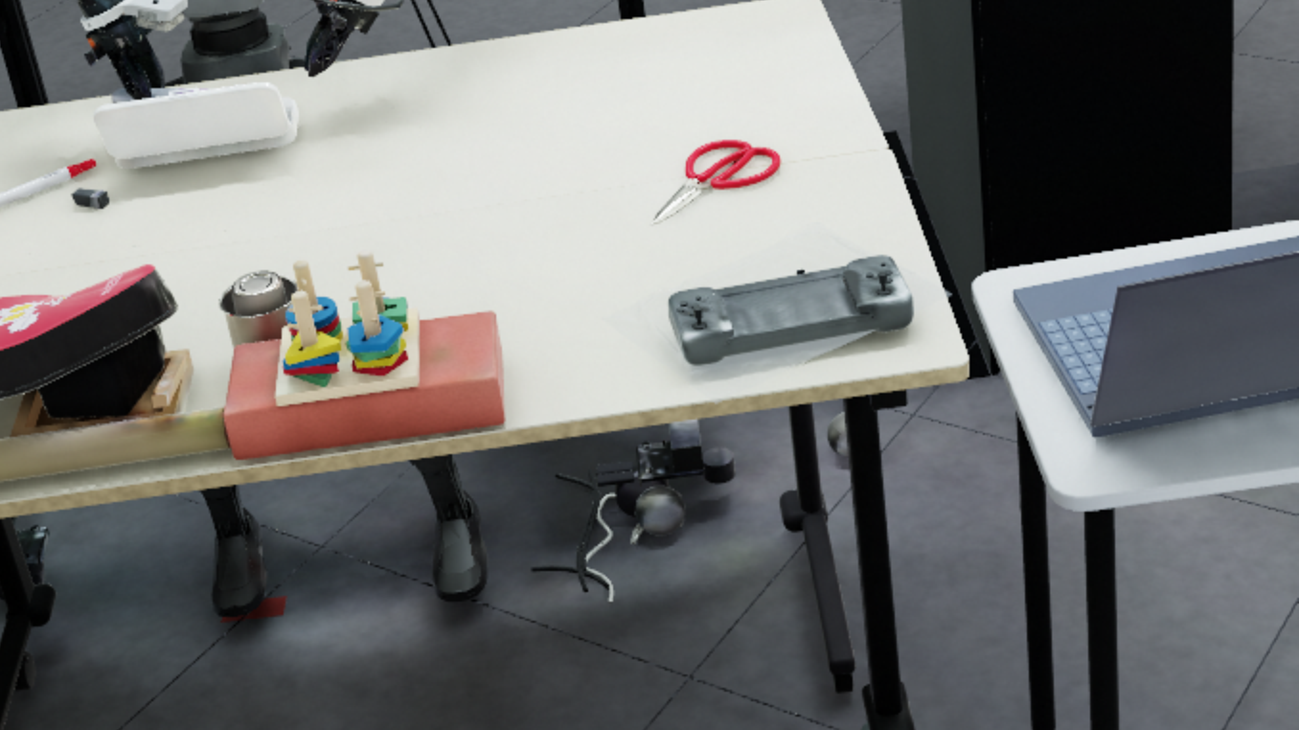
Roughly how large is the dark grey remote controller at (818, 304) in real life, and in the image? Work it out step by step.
Real size ≈ 21.2 cm
Opposite edges: (672, 331), (907, 289)
Size in pixels = sqrt((907 - 672)^2 + (331 - 289)^2) = 239 px
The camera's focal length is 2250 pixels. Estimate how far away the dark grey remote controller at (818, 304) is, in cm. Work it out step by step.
Distance = focal length * real size / size in pixels = 2250 * 21.2 / 239 = 199.6 cm
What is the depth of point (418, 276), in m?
2.209
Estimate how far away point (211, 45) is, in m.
2.777
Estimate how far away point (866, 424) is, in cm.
233.1
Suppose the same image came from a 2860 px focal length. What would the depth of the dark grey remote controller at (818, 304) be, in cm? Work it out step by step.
Distance = focal length * real size / size in pixels = 2860 * 21.2 / 239 = 253.7 cm
